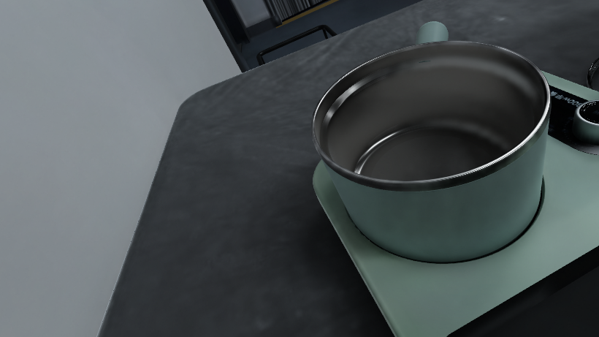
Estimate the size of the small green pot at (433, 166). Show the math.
Actual size ≈ 15.2 cm
Edges: (346, 208), (548, 82)
Size in the image = √((548 − 346)² + (208 − 82)²) = 238 px
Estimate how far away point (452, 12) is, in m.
0.611
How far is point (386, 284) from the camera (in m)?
0.236
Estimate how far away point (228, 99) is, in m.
0.681
